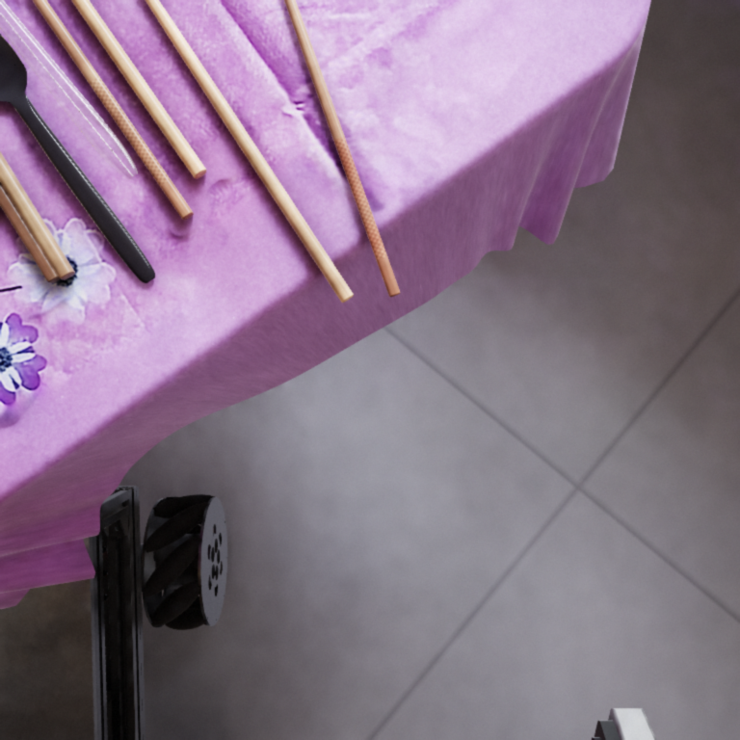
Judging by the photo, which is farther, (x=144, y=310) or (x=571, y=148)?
(x=571, y=148)

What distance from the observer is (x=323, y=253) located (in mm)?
380

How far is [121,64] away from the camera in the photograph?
379mm

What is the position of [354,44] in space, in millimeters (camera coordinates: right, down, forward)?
(-8, -172, 386)

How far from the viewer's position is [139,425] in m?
0.45

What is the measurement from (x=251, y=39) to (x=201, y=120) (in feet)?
0.17

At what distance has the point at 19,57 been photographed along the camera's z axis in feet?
1.27

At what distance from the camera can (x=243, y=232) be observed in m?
0.39

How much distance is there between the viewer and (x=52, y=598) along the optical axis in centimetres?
79.6

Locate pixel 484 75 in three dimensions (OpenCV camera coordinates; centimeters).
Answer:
(6.1, -15.6, 38.6)

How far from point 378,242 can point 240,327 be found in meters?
0.09

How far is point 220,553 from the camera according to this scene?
1045mm

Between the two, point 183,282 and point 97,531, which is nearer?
point 183,282

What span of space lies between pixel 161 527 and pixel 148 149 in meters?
0.67

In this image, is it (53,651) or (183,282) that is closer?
(183,282)

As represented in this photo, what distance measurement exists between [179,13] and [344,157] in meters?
0.12

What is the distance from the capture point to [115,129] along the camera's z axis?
0.39 metres
